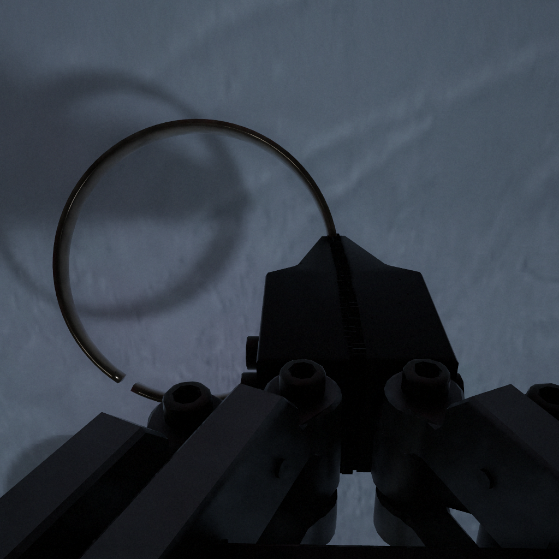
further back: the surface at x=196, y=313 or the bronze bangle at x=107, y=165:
surface at x=196, y=313
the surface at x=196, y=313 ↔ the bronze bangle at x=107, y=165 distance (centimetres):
4.9
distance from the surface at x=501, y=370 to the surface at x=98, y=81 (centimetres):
13.9
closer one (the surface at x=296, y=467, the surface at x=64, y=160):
surface at x=296, y=467
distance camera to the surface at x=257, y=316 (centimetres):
15.8
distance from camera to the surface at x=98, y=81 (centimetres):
16.0
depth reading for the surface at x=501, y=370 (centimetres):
15.6
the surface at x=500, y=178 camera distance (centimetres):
15.3
